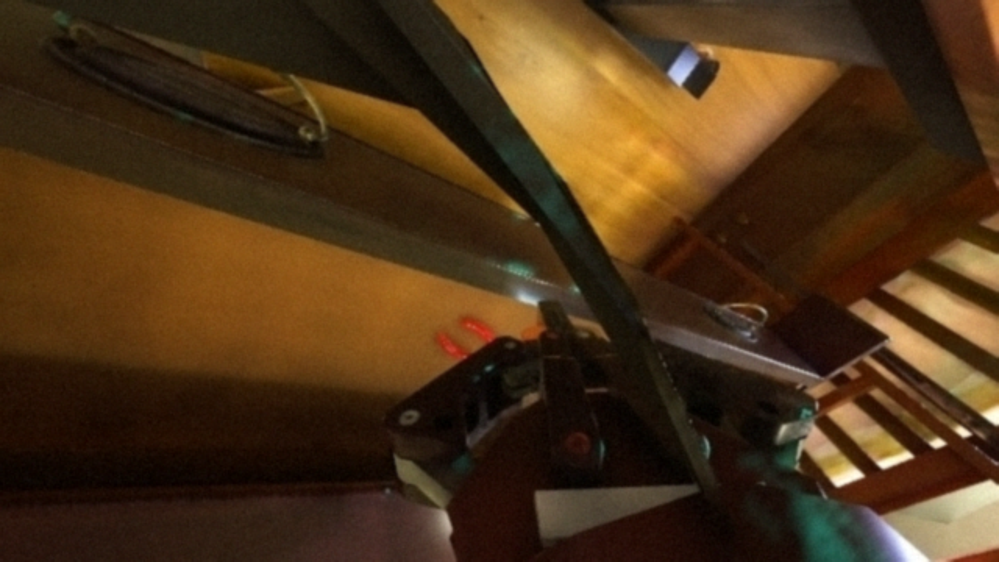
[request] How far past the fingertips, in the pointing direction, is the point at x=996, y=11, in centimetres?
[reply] about 6.7 centimetres
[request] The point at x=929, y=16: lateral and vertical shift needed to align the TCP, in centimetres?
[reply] 27.8 centimetres right and 17.8 centimetres up
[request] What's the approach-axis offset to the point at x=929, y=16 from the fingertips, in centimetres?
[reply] about 9.5 centimetres
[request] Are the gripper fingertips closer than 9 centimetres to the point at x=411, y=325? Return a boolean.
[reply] false
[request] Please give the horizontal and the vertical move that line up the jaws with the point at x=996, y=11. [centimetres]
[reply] 28.6 centimetres right and 17.0 centimetres up
